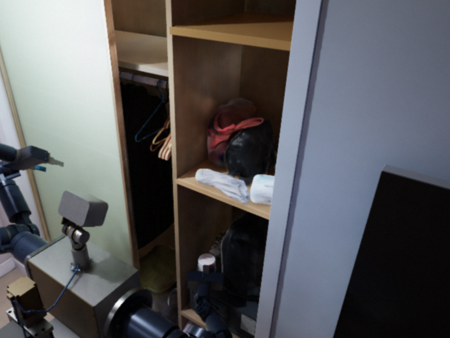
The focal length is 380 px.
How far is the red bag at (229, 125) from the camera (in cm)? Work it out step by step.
Actual size ≈ 28.5 cm
Opposite edges: (208, 152), (251, 101)
Size in the image = √((251 − 208)² + (152 − 101)²) = 67 px
Depth = focal length × actual size / size in the image = 380 × 28.5 / 67 = 161.6 cm
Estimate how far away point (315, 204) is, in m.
1.056
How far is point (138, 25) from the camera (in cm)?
187.3
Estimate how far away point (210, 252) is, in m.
1.811
